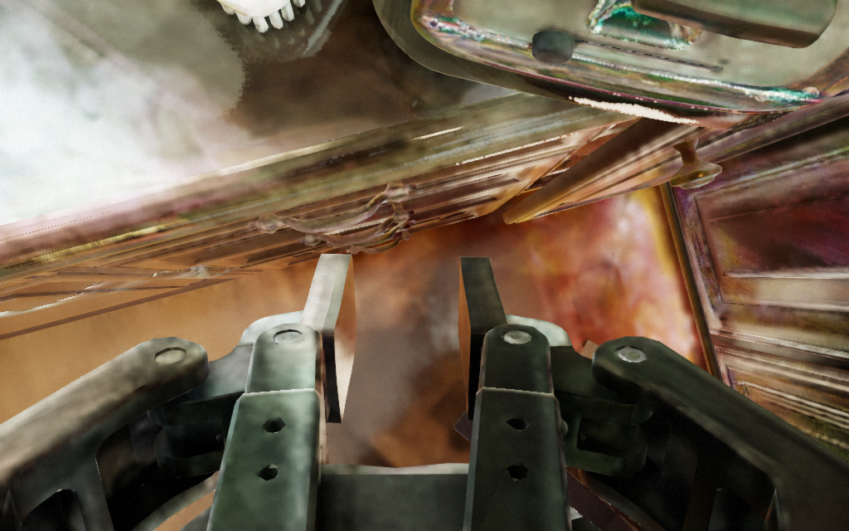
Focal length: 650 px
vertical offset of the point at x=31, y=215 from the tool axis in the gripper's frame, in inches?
0.5 inches down

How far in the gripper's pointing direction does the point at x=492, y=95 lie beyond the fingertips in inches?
approximately 4.5 inches

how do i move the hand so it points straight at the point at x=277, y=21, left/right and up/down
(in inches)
2.0 inches left / 2.2 inches up

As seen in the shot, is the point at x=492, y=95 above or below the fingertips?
above

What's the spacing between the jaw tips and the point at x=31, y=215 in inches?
approximately 6.8 inches

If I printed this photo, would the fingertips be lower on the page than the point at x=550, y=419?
no

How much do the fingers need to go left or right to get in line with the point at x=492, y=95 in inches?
1.2 inches right

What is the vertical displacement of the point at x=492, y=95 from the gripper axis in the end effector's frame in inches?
1.2 inches up

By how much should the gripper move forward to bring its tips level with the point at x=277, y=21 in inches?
approximately 4.6 inches

